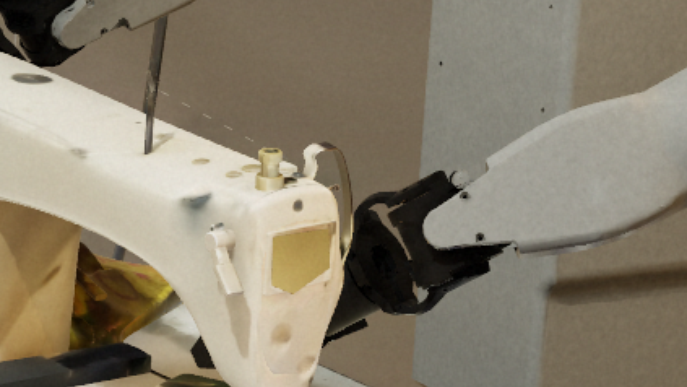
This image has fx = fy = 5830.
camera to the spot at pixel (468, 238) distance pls 3.95 m
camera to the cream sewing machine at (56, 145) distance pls 4.00 m
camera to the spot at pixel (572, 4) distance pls 4.16 m
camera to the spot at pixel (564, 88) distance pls 4.18 m
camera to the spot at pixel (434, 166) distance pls 4.33 m
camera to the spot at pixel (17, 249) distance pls 4.12 m
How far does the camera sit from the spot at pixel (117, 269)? 4.32 m
